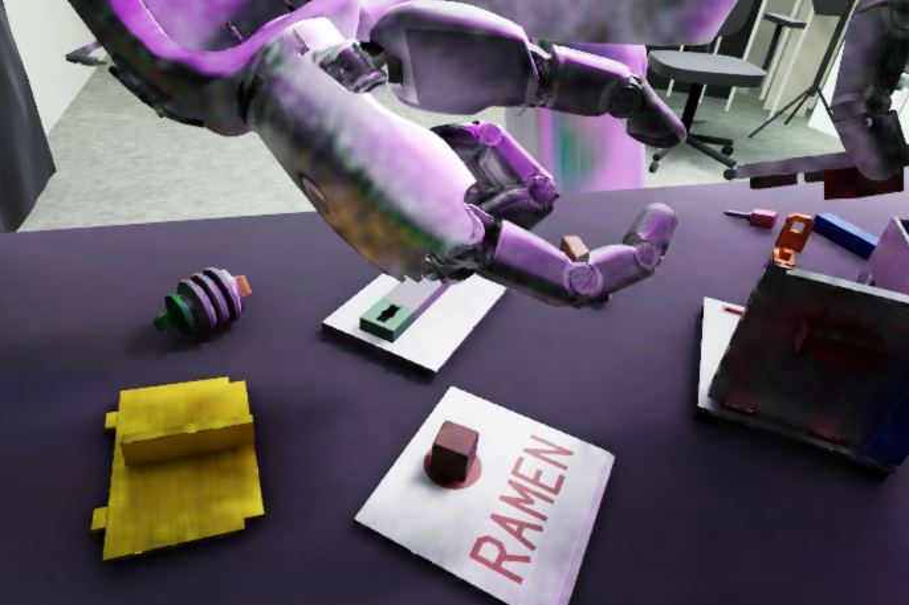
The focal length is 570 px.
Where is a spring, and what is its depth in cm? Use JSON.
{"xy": [212, 301], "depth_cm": 35.5}
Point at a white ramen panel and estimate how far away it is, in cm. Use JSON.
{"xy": [561, 478], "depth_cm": 28.9}
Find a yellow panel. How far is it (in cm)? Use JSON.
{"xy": [175, 454], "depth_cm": 28.2}
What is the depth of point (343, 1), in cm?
22.7
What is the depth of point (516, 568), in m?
0.25
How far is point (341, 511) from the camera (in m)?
0.27
